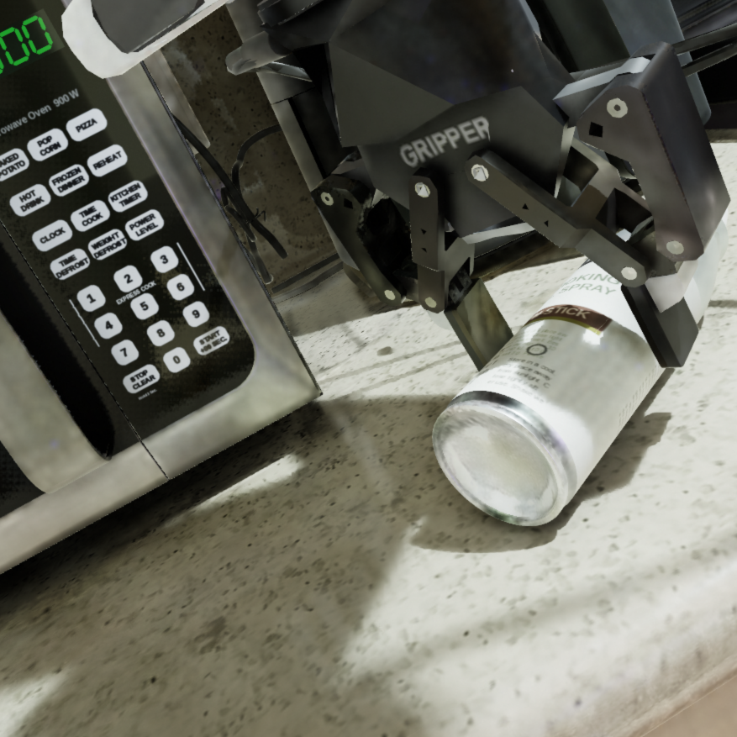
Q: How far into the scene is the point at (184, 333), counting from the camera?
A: approx. 397 mm
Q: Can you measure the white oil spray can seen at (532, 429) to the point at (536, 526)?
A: approx. 44 mm
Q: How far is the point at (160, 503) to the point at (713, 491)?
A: approx. 301 mm
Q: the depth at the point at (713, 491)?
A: approx. 265 mm
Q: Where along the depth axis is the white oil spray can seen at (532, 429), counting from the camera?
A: approx. 265 mm
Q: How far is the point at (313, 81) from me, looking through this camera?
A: approx. 272 mm
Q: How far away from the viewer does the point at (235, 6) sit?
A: approx. 585 mm
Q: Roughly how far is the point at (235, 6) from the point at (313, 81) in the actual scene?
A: approx. 359 mm
